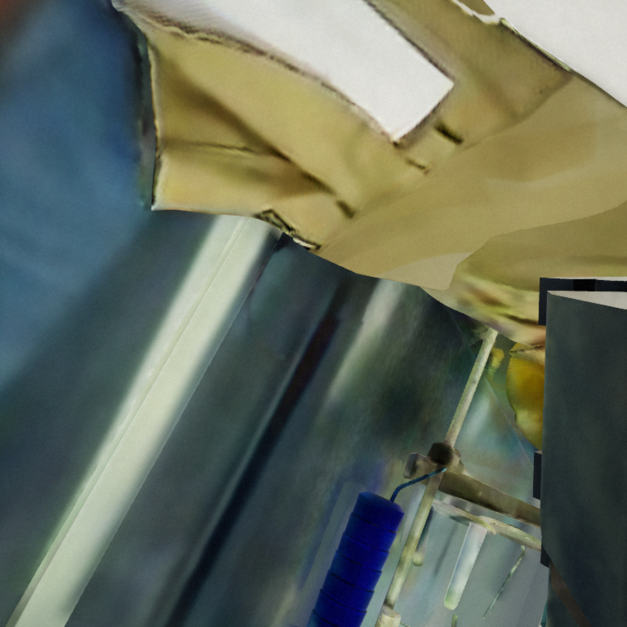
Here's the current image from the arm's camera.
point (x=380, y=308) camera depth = 35.1 inches
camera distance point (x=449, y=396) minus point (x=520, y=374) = 10.7 inches
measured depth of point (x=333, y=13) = 18.6 inches
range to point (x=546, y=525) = 2.3 inches
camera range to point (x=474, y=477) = 54.5 inches
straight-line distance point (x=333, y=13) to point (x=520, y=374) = 22.6 inches
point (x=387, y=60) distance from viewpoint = 19.5 inches
